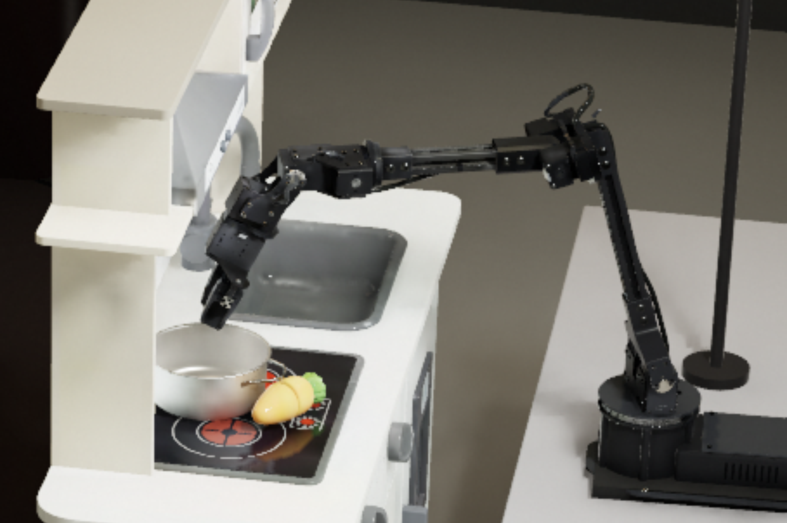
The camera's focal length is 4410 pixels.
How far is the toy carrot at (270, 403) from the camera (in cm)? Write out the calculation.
Real size ≈ 4.2 cm
Edge pixels: (255, 403), (297, 403)
Apparent size = 297 - 255 = 42 px
Depth = focal length * real size / apparent size = 4410 * 4.2 / 42 = 441.0 cm
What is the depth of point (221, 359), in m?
4.250
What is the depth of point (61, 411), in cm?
406.2
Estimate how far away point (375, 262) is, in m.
4.570
